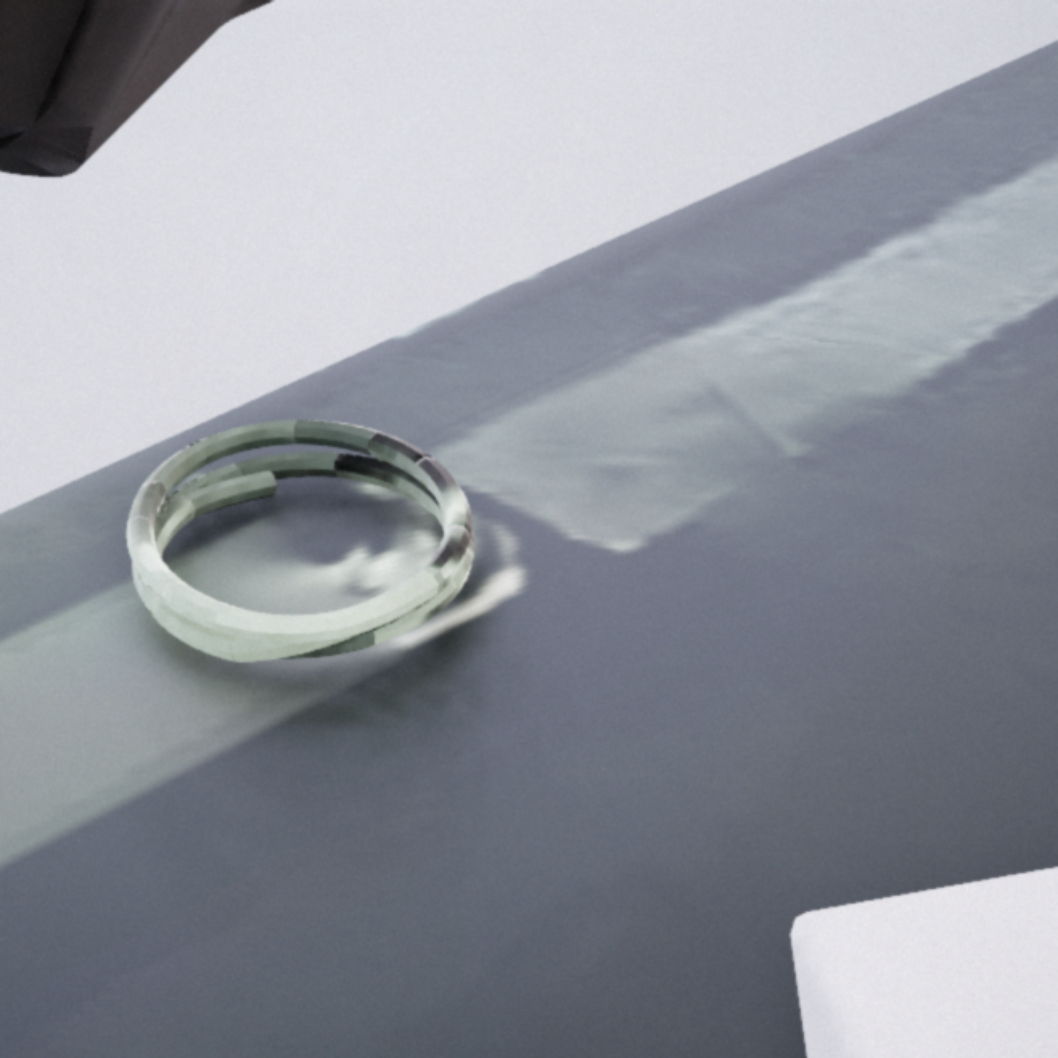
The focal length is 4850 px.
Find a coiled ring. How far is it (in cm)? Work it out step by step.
Position in the image: (405, 476)
Edge pixels: (128, 551), (472, 525)
Apparent size = sqrt((472 - 128)^2 + (551 - 525)^2) = 345 px
Actual size: about 4.2 cm
Depth = focal length * actual size / apparent size = 4850 * 4.2 / 345 = 59.0 cm
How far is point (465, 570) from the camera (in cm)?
57.5
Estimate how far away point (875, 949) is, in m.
0.401
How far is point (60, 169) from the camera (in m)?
0.286
